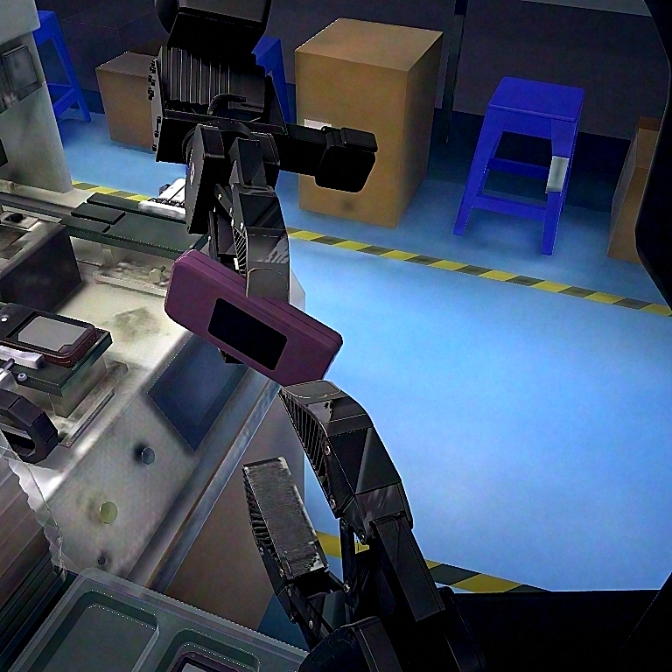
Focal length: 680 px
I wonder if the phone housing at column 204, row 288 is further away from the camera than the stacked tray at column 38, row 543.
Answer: No.
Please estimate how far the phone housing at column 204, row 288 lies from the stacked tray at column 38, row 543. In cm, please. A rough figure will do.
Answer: 25 cm.
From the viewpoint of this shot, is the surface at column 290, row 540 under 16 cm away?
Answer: No.
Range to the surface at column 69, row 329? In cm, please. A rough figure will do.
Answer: 68 cm.
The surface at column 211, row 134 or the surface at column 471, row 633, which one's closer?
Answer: The surface at column 471, row 633.
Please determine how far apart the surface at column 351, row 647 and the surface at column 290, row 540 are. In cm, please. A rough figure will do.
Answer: 10 cm.
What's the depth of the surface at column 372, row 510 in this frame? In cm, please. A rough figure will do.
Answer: 29 cm.
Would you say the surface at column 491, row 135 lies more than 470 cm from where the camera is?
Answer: No.
